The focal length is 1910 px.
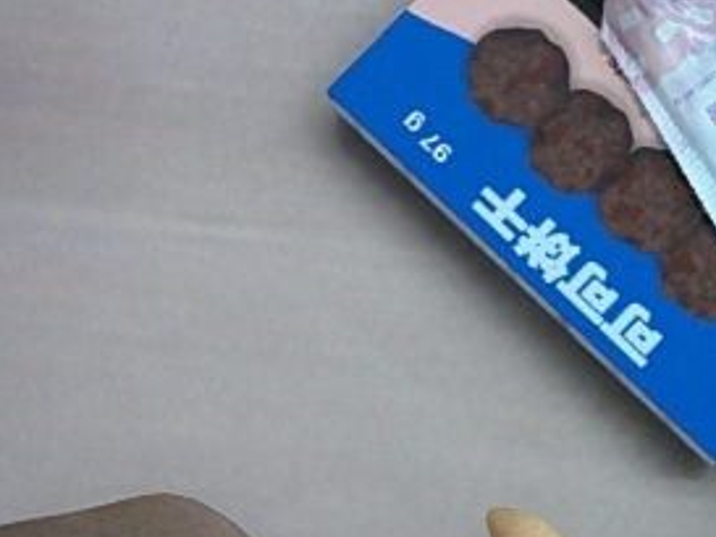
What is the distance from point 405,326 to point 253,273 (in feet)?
0.216

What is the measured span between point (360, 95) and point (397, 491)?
0.159 meters

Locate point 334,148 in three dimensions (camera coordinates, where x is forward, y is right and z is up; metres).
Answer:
(0.788, -0.009, 0.050)

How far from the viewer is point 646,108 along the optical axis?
0.736m

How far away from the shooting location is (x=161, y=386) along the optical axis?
2.569 ft

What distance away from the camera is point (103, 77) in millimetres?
802

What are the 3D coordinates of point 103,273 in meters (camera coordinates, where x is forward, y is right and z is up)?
(0.791, -0.103, -0.002)

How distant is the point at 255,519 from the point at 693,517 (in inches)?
6.91

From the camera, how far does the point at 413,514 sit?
765mm

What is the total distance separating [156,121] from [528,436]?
0.659 ft

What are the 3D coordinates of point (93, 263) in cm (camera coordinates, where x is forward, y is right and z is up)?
(79.2, -10.7, 0.2)

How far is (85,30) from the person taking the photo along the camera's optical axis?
0.805 metres

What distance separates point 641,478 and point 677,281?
3.37 inches

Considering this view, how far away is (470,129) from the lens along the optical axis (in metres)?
0.742

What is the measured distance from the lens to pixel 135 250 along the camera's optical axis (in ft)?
2.596

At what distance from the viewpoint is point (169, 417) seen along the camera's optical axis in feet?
2.562

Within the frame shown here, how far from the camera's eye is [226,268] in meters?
0.786

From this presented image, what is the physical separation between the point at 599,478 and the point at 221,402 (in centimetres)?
15.6
